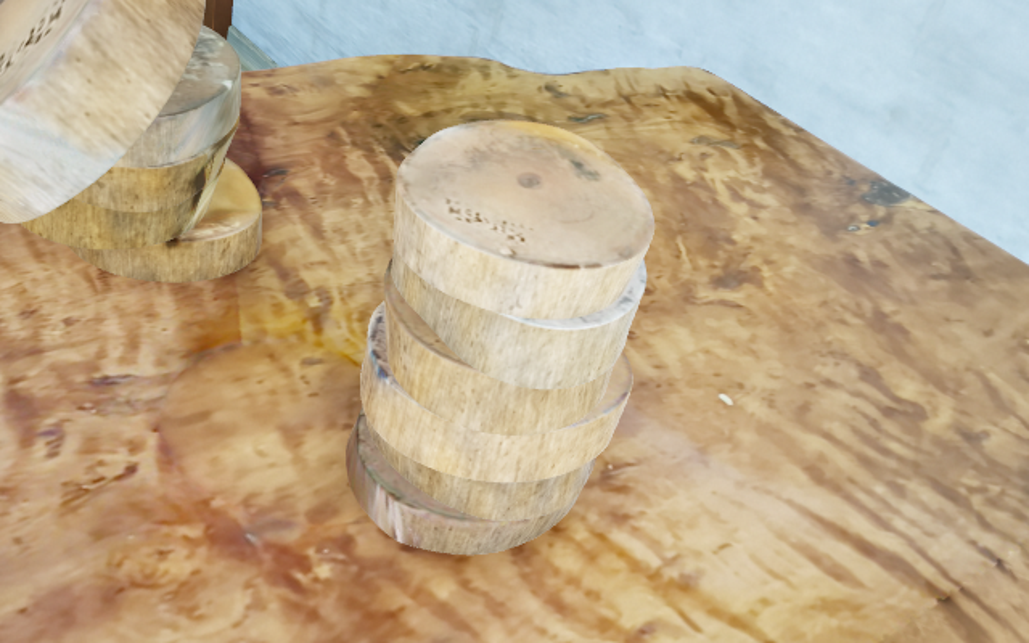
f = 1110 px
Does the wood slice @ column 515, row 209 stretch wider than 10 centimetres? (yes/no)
No
